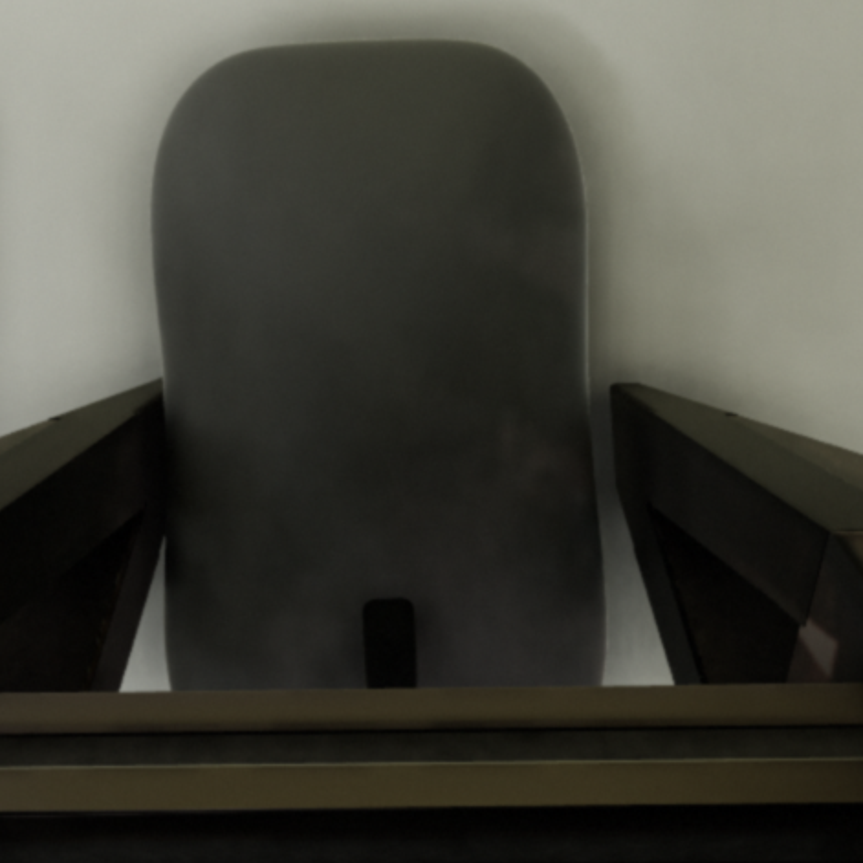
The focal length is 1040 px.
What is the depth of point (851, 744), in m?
0.080
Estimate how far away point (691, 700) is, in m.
0.083
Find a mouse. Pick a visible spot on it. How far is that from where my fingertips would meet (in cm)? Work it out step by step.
Where the fingertips would meet: at (387, 403), depth: about 16.1 cm
Mouse: at (404, 211), depth: about 13.5 cm
Forward = object depth - fingertip depth = 13.5 - 16.1 = -2.6 cm
Right of the fingertips: about 0.2 cm
Down from the fingertips: about -2.7 cm
Total distance = sqrt(forward^2 + right^2 + down^2) = sqrt((-2.6)^2 + 0.2^2 + (-2.7)^2) = 3.8 cm
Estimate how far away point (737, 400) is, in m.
0.169
